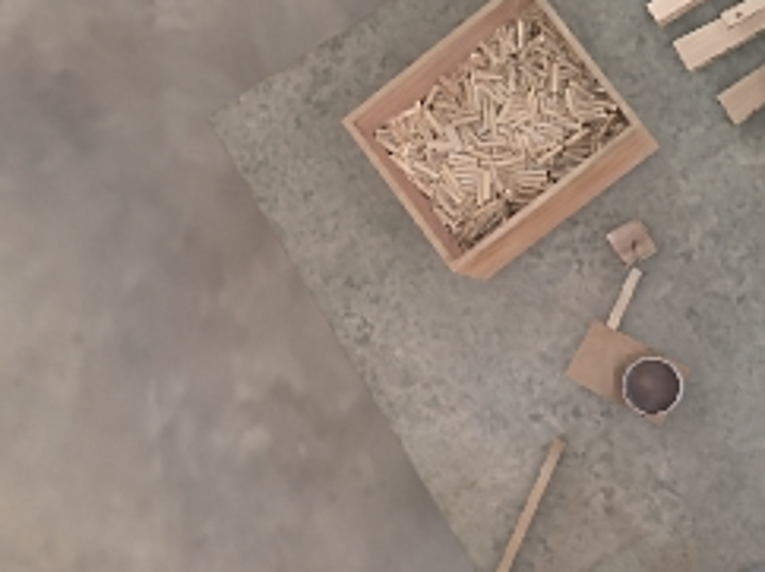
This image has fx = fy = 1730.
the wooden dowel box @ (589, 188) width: 1.0 feet
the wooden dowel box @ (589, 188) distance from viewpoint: 7.8 feet
